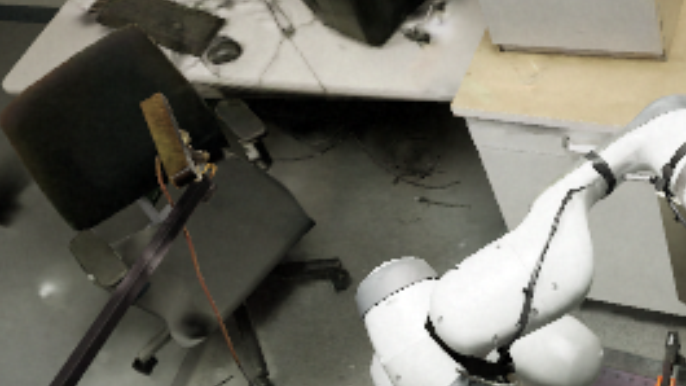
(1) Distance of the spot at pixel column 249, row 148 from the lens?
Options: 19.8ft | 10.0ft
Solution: 10.0ft
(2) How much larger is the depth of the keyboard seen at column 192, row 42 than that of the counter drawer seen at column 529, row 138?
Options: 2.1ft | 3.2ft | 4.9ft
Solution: 2.1ft
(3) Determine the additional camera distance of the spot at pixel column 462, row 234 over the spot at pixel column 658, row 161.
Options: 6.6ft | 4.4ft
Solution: 6.6ft
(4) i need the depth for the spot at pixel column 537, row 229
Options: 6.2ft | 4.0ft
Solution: 4.0ft
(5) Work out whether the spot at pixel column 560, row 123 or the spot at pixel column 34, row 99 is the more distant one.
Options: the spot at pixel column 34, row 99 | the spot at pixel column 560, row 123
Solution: the spot at pixel column 34, row 99
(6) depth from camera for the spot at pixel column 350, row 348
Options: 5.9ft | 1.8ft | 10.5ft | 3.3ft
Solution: 10.5ft
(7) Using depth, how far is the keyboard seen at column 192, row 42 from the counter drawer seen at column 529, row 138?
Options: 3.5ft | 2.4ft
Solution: 3.5ft
